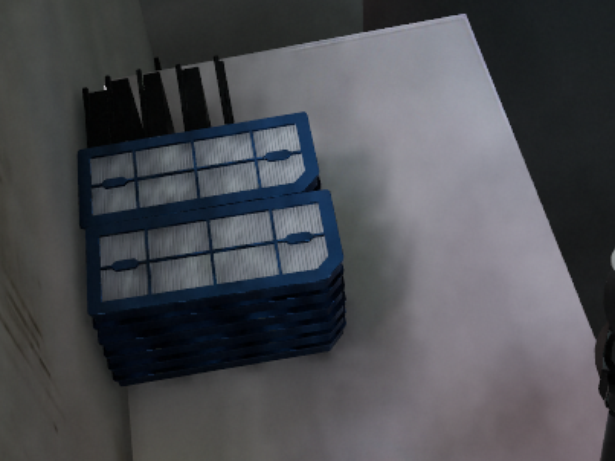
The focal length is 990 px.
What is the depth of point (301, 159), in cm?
84.3
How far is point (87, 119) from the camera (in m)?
0.933
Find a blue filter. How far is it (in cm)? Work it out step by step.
Pixel: (243, 251)
Edge pixels: (87, 276), (340, 236)
Apparent size = sqrt((340 - 87)^2 + (276 - 236)^2) = 256 px
Actual size ≈ 20.6 cm
Depth = focal length * actual size / apparent size = 990 * 20.6 / 256 = 79.7 cm
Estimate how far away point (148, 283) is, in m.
0.790
